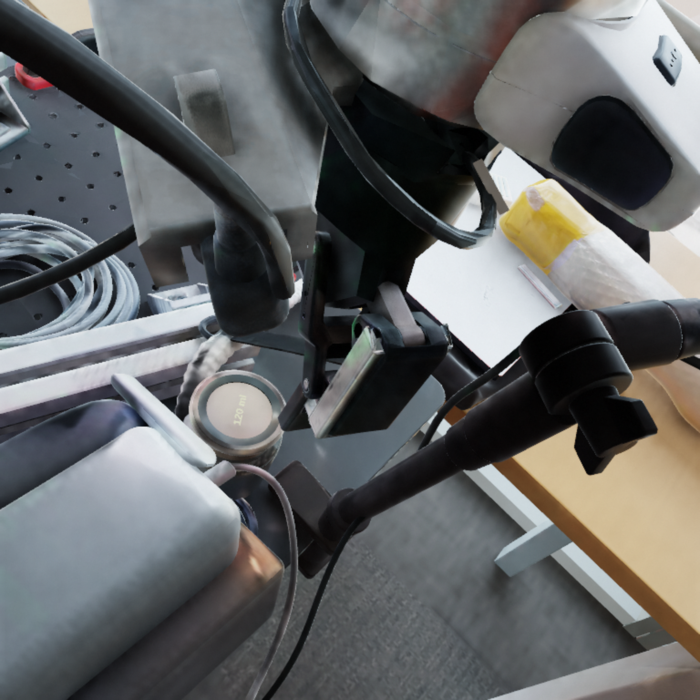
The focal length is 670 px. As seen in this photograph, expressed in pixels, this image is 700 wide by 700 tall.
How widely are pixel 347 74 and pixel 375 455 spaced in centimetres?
32.9

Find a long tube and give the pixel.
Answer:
(574, 253)

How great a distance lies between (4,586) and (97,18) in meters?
0.22

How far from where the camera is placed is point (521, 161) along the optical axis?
0.81 m

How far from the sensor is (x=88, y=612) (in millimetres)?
269

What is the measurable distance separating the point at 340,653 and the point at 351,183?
1.11 meters

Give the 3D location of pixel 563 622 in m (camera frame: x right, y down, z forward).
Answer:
(0.425, 0.541, 1.329)

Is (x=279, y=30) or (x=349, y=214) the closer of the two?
(x=279, y=30)

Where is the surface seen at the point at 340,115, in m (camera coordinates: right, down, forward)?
(-0.002, -0.052, 0.149)

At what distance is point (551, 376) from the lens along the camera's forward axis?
0.24m

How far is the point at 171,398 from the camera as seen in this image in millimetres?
449

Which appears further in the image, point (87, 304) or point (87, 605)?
point (87, 304)

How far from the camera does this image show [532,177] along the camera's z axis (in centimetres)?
79.6

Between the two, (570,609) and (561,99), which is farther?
(570,609)

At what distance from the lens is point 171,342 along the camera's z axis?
42.5 cm

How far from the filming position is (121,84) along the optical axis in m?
0.07

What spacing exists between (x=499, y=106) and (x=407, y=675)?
119.1 centimetres

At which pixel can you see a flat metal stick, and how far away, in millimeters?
(548, 295), 677 millimeters

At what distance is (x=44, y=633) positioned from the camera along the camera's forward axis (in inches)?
10.26
